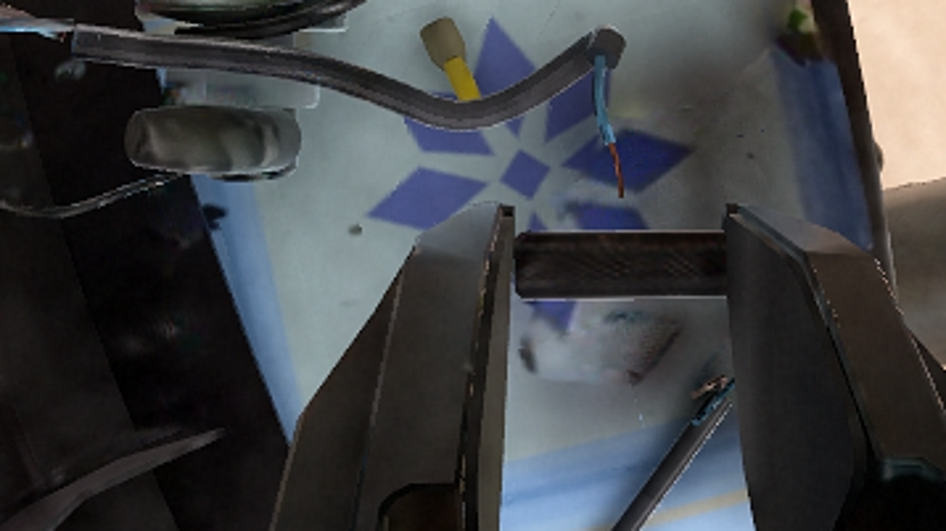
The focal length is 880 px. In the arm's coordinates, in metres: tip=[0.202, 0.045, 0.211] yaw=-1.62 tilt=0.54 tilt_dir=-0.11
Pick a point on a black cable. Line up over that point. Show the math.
Black cable: pixel (99, 43)
Where the gripper would land: (573, 199)
Offset right in the picture ≈ -0.093 m
Offset up in the picture ≈ 0.031 m
Picture right, in the arm's axes = (cos(yaw), sin(yaw)) = (cos(-1.62), sin(-1.62)) = (-0.049, -0.999)
Picture up, in the arm's axes = (-sin(yaw), cos(yaw)) = (0.999, -0.049)
Move = offset right × picture right + offset up × picture up = -0.093 × (-0.049, -0.999) + 0.031 × (0.999, -0.049) = (0.036, 0.091) m
Goal = tip + move = (0.202, 0.045) + (0.036, 0.091) = (0.238, 0.136) m
Distance to move = √(0.036² + 0.091²) = 0.098 m
Lined up to begin with (within 0.02 m)? 0.098 ≥ 0.02, so no
